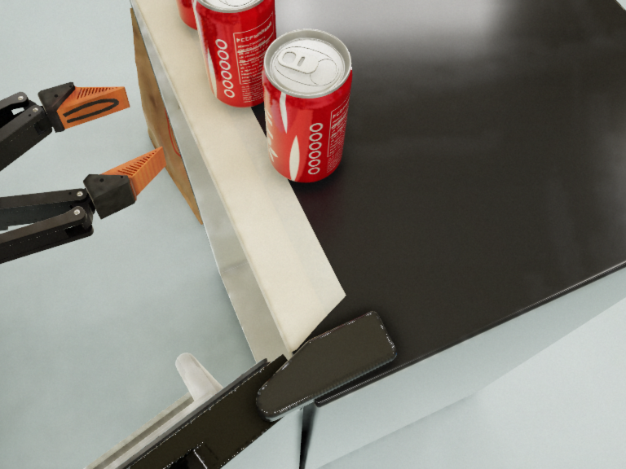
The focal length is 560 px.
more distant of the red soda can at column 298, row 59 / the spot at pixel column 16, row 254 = spot at pixel column 16, row 254
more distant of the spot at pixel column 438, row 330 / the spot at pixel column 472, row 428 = spot at pixel column 472, row 428
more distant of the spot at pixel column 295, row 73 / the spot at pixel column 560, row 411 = spot at pixel column 560, row 411
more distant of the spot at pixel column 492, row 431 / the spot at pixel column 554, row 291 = spot at pixel column 492, row 431
